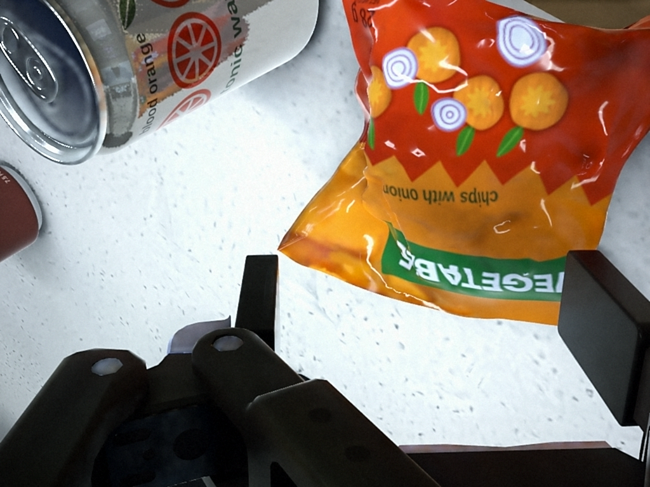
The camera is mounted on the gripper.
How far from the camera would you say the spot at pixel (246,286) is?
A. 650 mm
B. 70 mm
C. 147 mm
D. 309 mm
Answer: C
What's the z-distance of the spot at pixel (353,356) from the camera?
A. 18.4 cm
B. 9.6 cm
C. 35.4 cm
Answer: C
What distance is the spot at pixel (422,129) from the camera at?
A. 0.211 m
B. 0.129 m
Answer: A
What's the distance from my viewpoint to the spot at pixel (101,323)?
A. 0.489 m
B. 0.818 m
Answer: A
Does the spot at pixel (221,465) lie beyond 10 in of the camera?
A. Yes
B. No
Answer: B
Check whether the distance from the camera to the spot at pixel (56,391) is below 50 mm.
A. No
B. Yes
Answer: A
